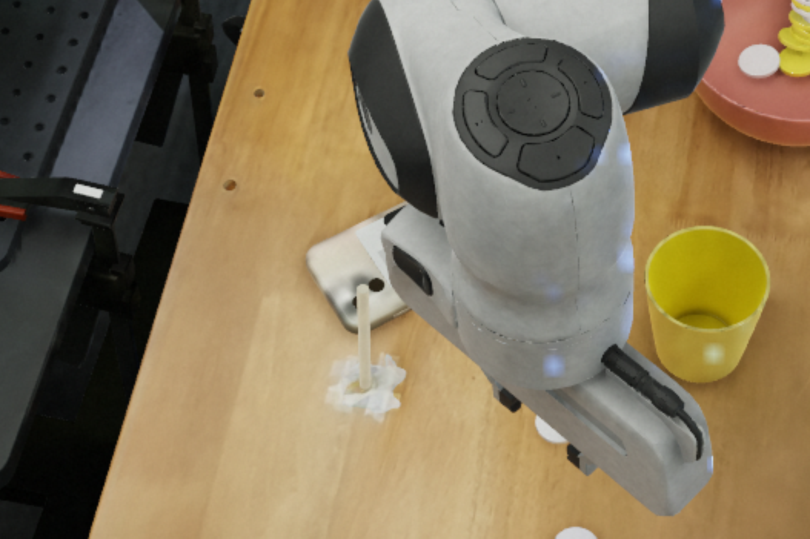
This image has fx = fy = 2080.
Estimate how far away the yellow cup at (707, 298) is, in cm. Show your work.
Real size ≈ 10.1 cm
Edge pixels: (707, 225), (707, 381)
Size in pixels = 381 - 225 = 156 px
Depth = focal length · real size / size in pixels = 2080 · 10.1 / 156 = 134.7 cm
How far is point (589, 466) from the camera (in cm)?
110.2
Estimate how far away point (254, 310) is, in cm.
135.9
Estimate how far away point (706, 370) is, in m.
1.305
